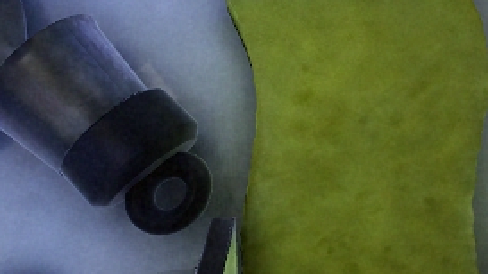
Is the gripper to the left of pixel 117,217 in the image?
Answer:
no
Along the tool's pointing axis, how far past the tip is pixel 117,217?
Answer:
0.8 centimetres
